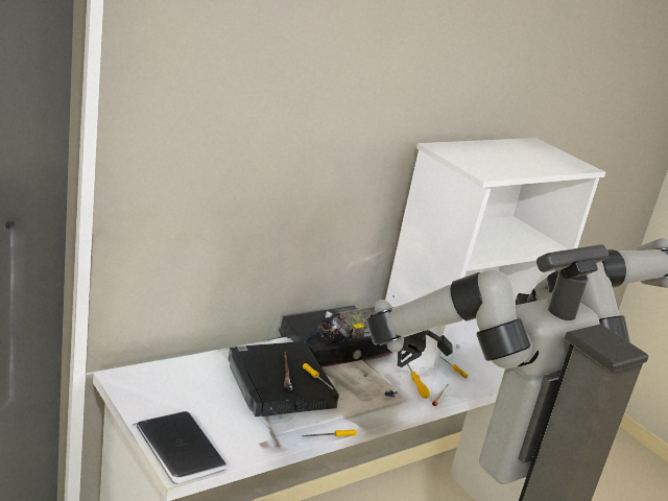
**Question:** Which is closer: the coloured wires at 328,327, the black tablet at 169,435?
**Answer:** the black tablet

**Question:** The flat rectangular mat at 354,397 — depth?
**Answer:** 2.19 m

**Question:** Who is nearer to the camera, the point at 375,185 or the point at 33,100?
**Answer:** the point at 33,100

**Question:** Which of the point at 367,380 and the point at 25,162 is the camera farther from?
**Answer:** the point at 367,380

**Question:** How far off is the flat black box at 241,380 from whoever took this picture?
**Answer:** 2.12 m

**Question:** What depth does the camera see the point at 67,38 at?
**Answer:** 1.89 m

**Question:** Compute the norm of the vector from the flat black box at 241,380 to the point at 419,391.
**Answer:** 0.48 m

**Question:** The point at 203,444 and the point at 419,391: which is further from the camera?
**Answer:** the point at 419,391

